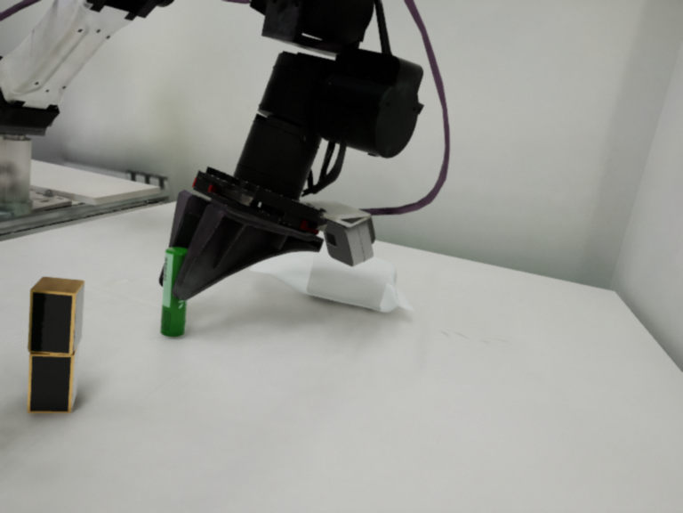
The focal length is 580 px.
Prompt: Guess how far the spot at pixel column 377, row 427 is from the lens.
Response: Approx. 37.8 cm

Prompt: Guess how far the spot at pixel column 641, row 367 is from the lens.
Response: Approx. 57.2 cm

Prompt: Guess how far the spot at pixel column 407, row 66 is from the lens.
Response: Approx. 40.7 cm

Prompt: Guess how far the spot at pixel column 143, row 357 is from the lens.
Response: Approx. 41.7 cm

Prompt: Guess how far the spot at pixel column 526, row 509 is from the lens.
Response: Approx. 32.0 cm

Prompt: Guess how far the spot at pixel column 44, row 470 is from the lens.
Response: Approx. 28.6 cm

